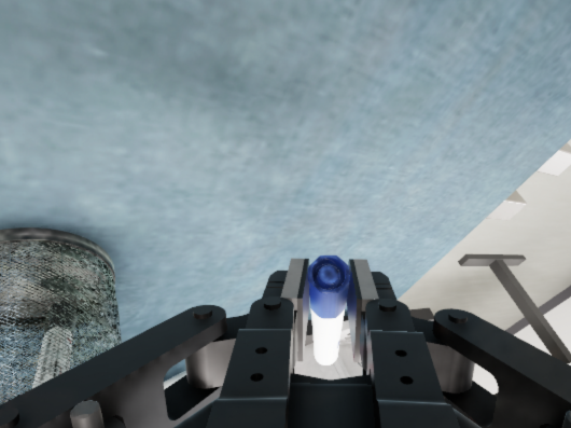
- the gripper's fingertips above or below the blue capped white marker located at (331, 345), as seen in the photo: above
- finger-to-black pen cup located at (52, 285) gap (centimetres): 13
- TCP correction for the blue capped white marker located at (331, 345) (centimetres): right 0, down 5
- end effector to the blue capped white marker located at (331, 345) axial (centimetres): 5
